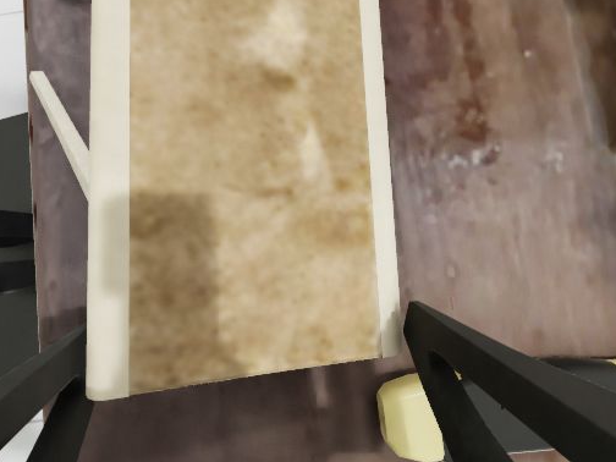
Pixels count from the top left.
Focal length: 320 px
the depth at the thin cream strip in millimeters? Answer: Depth: 160 mm.
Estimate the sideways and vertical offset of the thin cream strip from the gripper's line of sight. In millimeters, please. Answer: Correction is 84 mm to the left and 31 mm up.
